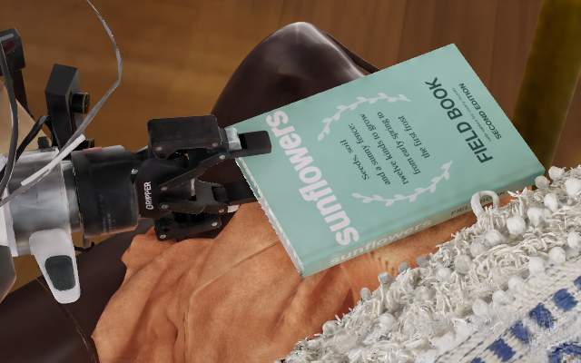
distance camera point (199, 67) about 248 centimetres
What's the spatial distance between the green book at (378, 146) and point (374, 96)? about 6 centimetres
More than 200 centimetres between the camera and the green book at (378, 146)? no
